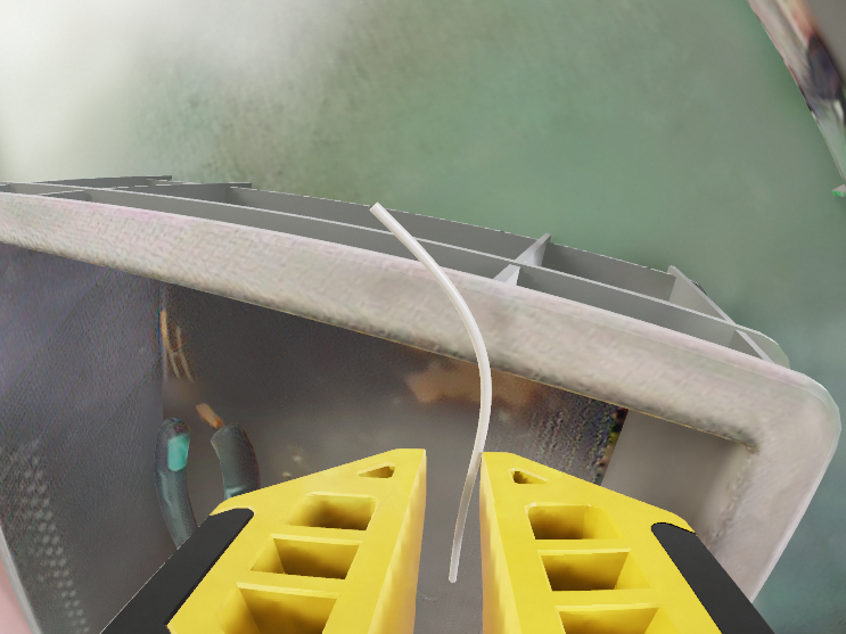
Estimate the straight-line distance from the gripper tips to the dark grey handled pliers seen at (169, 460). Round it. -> around 8 inches
